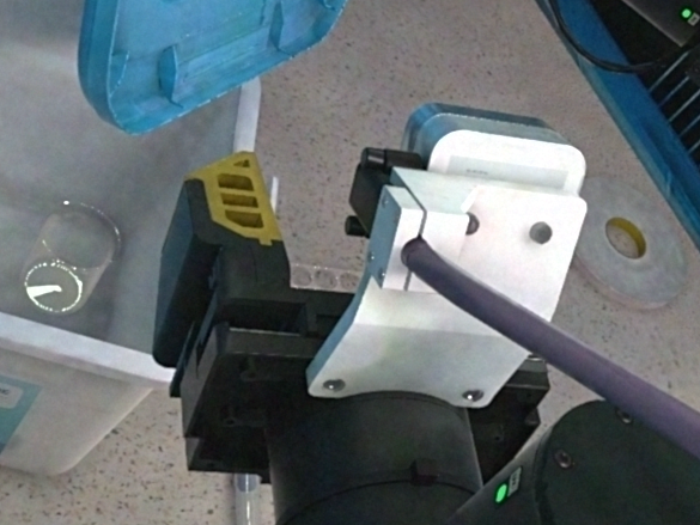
So which is further, point (468, 256) or the tape roll at (631, 286)?
Answer: The tape roll at (631, 286)
hey which is further back, point (537, 432) or point (195, 486)
Answer: Point (537, 432)
Does point (257, 275) sit beyond the 600 millimeters mark from the camera? Reply YES or NO.
Answer: NO
Please tell me the depth of point (393, 146) as seen from the camera.
Answer: ~1025 millimeters
Work out how far the tape roll at (631, 286) is from point (195, 486).
Answer: ~429 millimeters
Does point (171, 301) fall at a range of less than 200 millimeters from the camera? Reply YES or NO.
Answer: NO
I'd like the distance from the camera to point (178, 104).
Answer: ~558 millimeters
